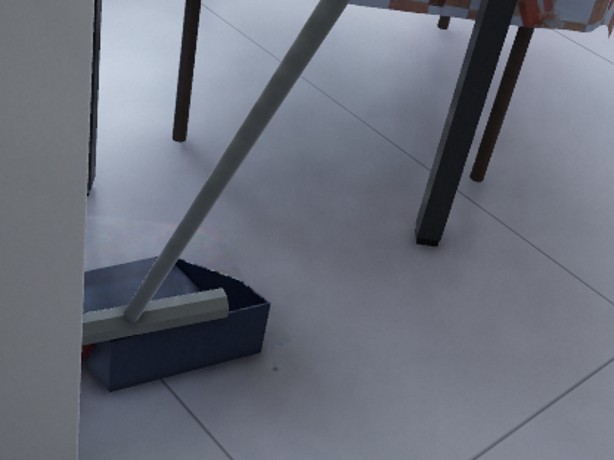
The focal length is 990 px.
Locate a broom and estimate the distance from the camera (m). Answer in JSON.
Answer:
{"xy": [310, 37], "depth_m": 0.843}

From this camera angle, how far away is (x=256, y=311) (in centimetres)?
143.3

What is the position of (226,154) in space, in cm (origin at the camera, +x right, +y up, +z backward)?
(-8.2, 7.7, -99.9)

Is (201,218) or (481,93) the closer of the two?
(201,218)

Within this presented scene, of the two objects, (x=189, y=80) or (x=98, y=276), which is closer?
(x=98, y=276)

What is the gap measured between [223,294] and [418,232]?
49.0 centimetres

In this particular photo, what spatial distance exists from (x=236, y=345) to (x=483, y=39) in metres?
0.59

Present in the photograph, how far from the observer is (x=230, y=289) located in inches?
59.17

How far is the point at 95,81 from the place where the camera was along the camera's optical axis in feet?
5.15

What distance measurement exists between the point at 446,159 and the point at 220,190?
681 mm

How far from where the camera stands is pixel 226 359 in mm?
1472

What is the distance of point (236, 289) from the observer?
1490 mm

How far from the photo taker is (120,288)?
1.55 meters

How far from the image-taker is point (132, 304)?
1.28 m

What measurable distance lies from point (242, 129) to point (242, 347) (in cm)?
57.8

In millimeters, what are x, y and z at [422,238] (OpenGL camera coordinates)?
(203, -14, -1750)

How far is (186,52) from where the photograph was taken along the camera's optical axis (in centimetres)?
175.6

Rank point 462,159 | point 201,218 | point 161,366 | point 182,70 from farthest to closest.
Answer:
point 182,70 → point 462,159 → point 161,366 → point 201,218
